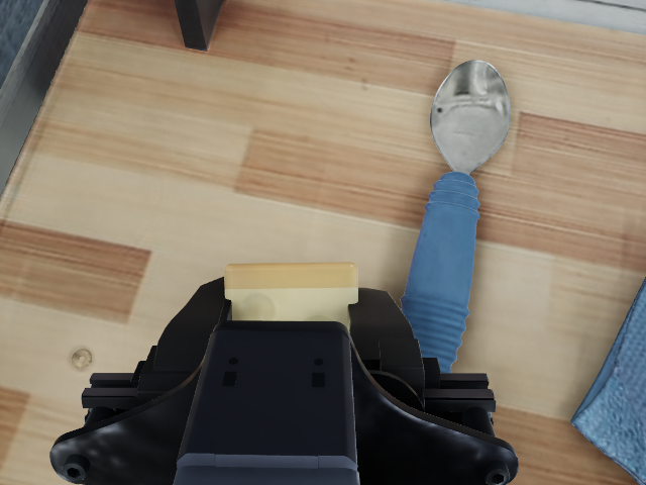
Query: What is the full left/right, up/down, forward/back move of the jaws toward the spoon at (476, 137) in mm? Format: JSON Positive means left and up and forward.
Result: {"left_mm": -69, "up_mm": 30, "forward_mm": 83}
